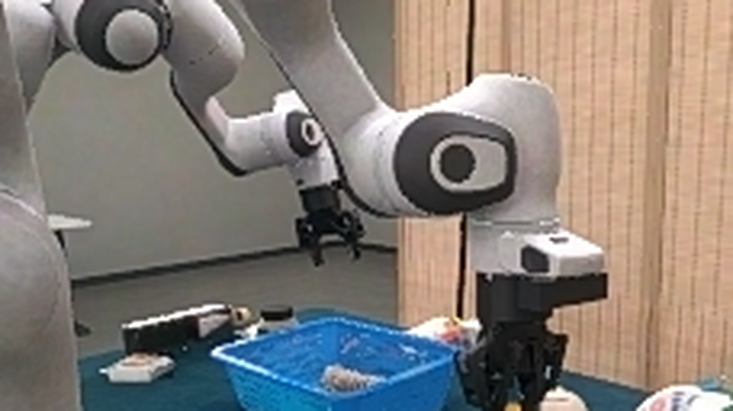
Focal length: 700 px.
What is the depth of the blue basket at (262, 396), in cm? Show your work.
Actual size ≈ 37.0 cm
Opposite edges: (212, 354), (440, 407)
Size in pixels = √((440 - 212)² + (407 - 354)²) = 234 px
Depth = focal length · actual size / size in pixels = 700 · 37.0 / 234 = 110.7 cm
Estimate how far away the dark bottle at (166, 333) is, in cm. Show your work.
Actual size ≈ 24.4 cm
Opposite edges: (125, 344), (240, 315)
Size in pixels = √((240 - 125)² + (344 - 315)²) = 119 px
Depth = focal length · actual size / size in pixels = 700 · 24.4 / 119 = 143.5 cm
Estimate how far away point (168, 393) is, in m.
1.232
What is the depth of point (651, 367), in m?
1.818
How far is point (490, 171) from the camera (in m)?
0.584
